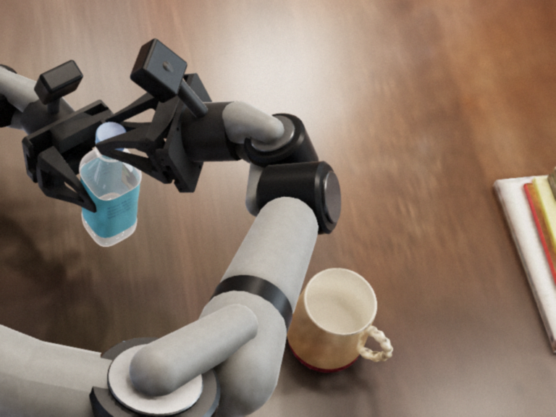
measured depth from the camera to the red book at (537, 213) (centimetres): 136.7
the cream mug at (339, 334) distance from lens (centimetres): 116.0
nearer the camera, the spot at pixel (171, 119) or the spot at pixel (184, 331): spot at pixel (184, 331)
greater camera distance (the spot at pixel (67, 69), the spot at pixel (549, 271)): spot at pixel (549, 271)
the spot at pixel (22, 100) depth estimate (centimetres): 119.4
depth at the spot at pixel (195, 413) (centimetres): 70.3
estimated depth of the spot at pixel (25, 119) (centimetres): 119.4
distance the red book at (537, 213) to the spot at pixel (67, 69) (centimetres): 61.5
